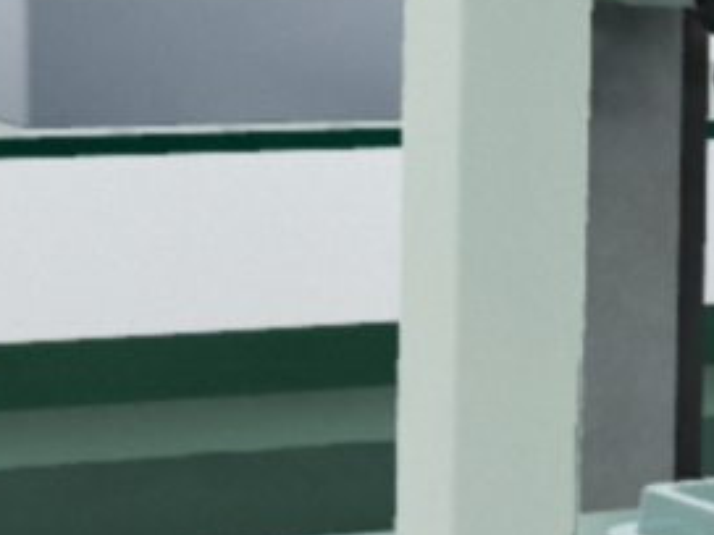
d(the metal post at (476, 533), pixel (612, 494)): 0.80 m
Distance (pixel (675, 376), pixel (694, 124)): 0.14 m
pixel (675, 376) rearward offset from the metal post at (476, 533): 0.79 m
pixel (694, 124) z distance from camera: 1.64 m
pixel (476, 268) distance from pixel (591, 300): 0.78 m
camera range to pixel (476, 268): 0.85 m
depth at pixel (458, 402): 0.85 m
